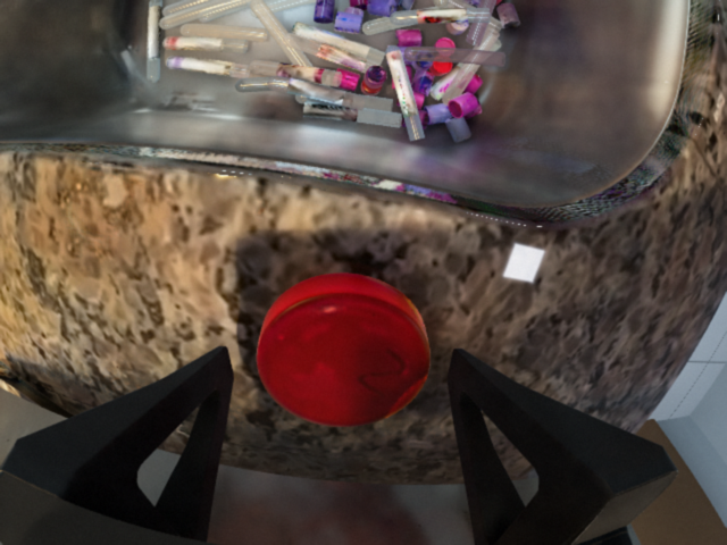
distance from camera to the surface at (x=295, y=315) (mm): 104
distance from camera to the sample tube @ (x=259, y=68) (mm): 243
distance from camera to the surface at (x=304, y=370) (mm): 114
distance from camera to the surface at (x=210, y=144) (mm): 117
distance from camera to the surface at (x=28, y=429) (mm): 101
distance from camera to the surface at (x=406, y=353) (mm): 113
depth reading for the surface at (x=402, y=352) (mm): 112
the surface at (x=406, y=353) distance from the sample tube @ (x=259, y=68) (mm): 247
